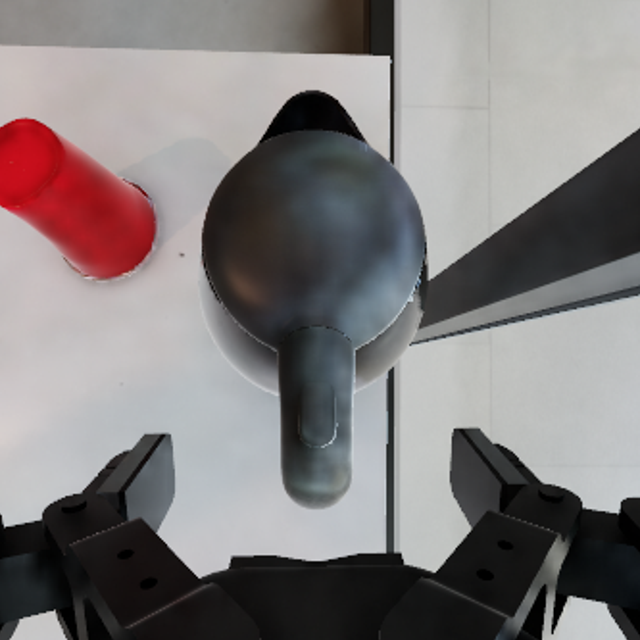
Question: Is the black kettle at (331,256) on the gripper's line, within 1 inch?
Answer: no

Question: Which of the red cup at (87,204) and point (250,346) is closer to the fingertips of the robot arm?
Answer: point (250,346)

Question: Looking at this frame, should the TCP go left to align with point (235,504)?
Answer: yes

Question: From the fingertips, how far forward (along the gripper axis) is the black kettle at (331,256)?
Answer: 3.4 inches

Question: Relative to the claw's center line in the wrist camera, how far up or down is point (235,504)?
Answer: down: 6.6 inches

